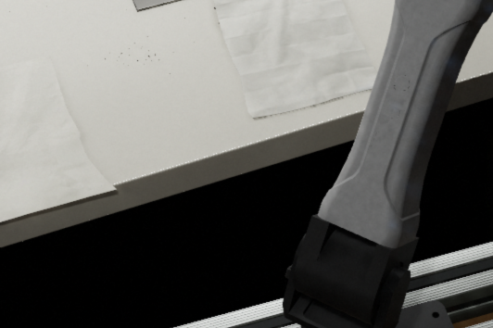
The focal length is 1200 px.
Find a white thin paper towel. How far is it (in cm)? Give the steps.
Pixel: (276, 30)
Endpoints: (230, 57), (351, 23)
Size in the image = √((351 − 230)² + (57 − 23)²) = 126 px
Real size ≈ 12.2 cm
Depth = focal length × real size / size in the image = 1200 × 12.2 / 126 = 116.2 cm
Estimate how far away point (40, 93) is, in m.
1.09
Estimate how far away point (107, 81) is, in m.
1.11
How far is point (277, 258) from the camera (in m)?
1.28
